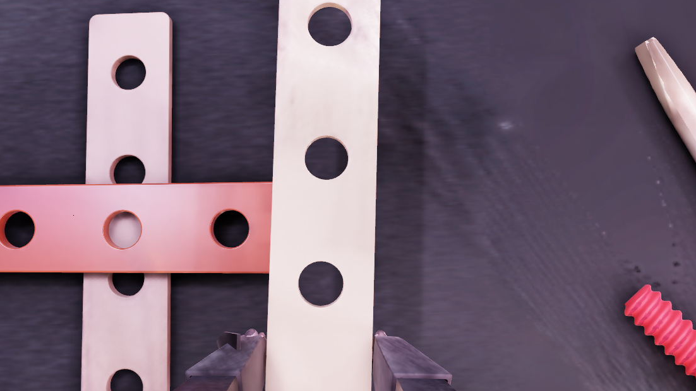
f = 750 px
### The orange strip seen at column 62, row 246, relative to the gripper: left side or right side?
left

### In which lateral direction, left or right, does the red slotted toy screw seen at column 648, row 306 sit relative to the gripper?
right

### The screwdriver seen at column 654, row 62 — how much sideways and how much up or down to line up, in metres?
0.112 right, 0.074 up

